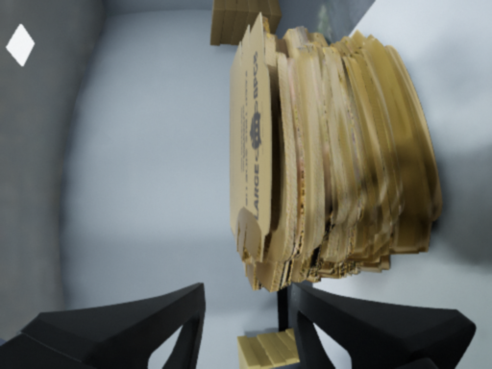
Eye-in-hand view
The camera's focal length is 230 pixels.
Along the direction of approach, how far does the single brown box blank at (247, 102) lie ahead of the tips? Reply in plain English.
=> Approx. 133mm.
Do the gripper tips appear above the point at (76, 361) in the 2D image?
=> Yes.
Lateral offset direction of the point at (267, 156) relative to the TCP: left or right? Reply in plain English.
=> Right.
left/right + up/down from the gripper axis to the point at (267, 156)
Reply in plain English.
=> You'd move 14mm right and 63mm up.
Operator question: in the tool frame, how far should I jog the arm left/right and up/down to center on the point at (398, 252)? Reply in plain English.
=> It's 129mm right and 14mm down.
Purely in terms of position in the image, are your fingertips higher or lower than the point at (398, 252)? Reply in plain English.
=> In the image, the fingertips appear lower than the point at (398, 252).
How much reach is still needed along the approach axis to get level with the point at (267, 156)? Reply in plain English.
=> I'd say 64mm.
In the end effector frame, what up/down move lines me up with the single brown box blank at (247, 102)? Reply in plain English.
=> Offset is 118mm up.
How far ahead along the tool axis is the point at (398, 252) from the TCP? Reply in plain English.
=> 63mm.
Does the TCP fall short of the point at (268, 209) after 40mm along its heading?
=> Yes.
